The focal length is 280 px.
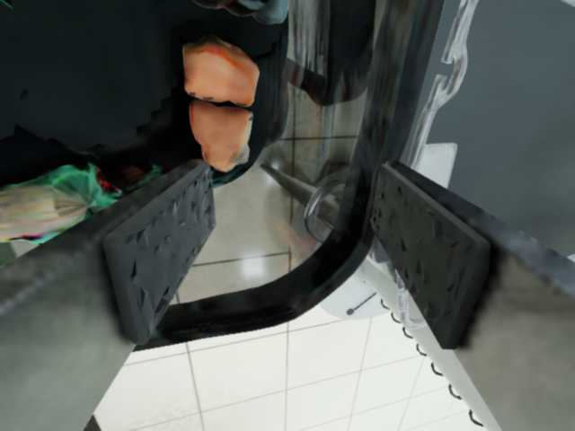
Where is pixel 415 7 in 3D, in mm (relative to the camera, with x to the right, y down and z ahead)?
(53, -86, 115)

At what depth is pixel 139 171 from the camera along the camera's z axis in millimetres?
317

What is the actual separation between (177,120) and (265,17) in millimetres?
140

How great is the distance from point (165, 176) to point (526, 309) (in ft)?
0.241

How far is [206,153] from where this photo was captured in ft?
1.012

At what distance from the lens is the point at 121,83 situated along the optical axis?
0.240 metres

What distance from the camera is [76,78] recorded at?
0.755ft

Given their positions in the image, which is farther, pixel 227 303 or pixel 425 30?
pixel 227 303

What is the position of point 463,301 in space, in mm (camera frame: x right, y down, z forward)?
(28, 14, 45)

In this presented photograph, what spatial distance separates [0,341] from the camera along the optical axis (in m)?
0.027

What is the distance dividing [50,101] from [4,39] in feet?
0.153

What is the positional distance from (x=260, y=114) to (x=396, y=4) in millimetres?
224

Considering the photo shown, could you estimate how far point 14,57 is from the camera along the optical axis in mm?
215

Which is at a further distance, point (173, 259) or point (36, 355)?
point (173, 259)

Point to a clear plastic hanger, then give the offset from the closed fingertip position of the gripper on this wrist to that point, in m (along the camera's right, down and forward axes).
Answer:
[427, 162], offset (0.135, -0.045, 0.181)

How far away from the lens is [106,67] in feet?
0.761

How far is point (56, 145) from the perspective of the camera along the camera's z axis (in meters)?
0.248

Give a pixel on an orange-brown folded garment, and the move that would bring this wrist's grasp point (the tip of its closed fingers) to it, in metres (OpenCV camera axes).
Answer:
(223, 146), offset (-0.071, -0.067, 0.208)

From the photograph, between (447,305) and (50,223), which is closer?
(447,305)
